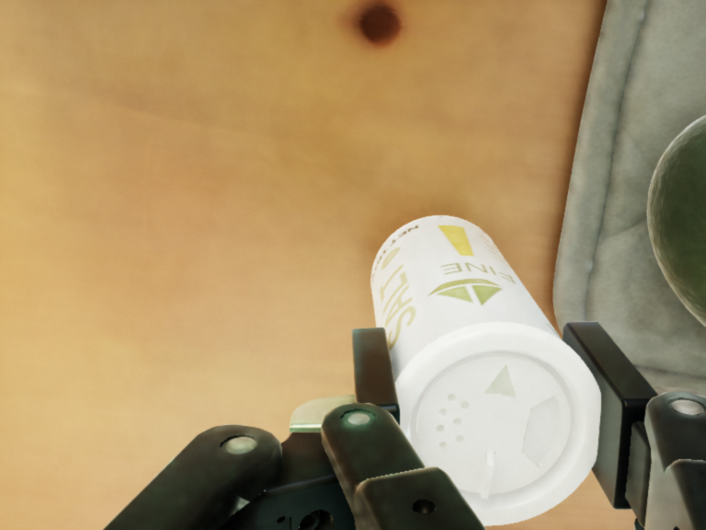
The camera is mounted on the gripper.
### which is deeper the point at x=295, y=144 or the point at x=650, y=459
point at x=295, y=144

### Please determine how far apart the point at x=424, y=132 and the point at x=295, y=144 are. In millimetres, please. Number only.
41

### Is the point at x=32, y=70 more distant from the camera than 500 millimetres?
No.

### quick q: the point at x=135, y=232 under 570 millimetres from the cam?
Yes.

